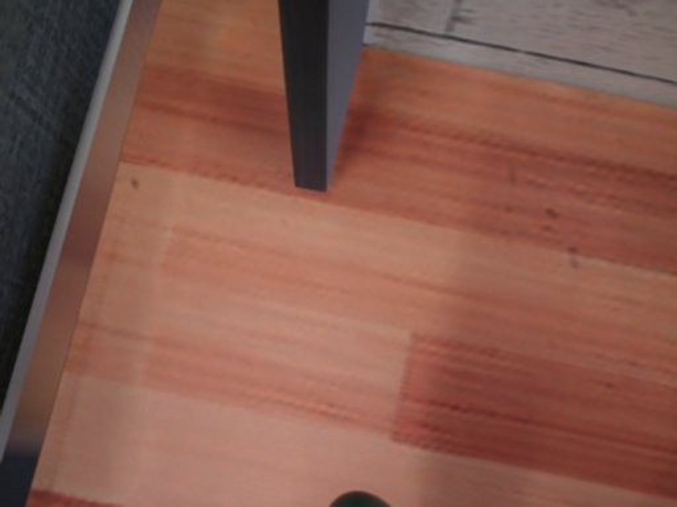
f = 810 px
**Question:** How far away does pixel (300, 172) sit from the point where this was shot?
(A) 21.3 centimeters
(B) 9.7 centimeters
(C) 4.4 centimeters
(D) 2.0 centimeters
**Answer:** A

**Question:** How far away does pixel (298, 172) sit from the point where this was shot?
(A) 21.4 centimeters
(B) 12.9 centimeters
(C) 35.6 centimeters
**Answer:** A

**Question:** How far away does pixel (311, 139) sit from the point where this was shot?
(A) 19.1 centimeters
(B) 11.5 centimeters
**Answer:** A

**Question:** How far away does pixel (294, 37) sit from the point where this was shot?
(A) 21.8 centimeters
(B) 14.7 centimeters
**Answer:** B

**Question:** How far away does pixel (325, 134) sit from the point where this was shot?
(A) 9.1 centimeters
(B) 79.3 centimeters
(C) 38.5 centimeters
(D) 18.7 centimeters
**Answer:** D

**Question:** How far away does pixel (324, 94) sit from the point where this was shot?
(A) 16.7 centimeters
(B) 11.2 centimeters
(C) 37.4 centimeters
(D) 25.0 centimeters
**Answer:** A

